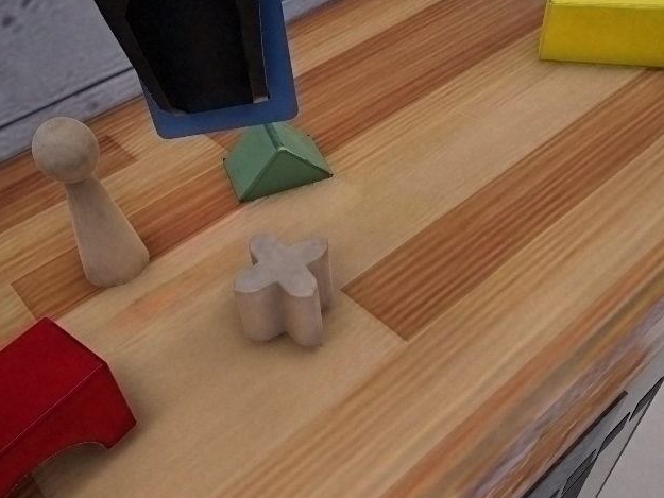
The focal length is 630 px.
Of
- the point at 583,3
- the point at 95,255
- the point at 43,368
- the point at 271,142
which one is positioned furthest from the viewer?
the point at 583,3

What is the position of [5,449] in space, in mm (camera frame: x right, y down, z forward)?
(-78, 48, 143)

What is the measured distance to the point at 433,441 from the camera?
0.172 m

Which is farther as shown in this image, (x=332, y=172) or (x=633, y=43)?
(x=633, y=43)

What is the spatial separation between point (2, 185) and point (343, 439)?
0.195 m

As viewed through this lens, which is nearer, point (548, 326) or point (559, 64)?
point (548, 326)

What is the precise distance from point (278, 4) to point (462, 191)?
14.5 centimetres

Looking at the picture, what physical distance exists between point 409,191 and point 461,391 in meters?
0.091

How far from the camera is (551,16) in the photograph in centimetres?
29.3

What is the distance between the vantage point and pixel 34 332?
0.169m

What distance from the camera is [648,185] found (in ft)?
0.792

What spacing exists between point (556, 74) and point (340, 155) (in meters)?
0.112

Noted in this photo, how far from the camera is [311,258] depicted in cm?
18.9

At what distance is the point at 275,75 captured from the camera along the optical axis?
4.93 inches

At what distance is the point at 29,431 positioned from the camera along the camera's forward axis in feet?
0.480

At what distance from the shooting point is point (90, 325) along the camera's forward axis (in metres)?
0.210

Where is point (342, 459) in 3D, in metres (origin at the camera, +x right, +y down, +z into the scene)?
(0.003, 0.058, 0.170)
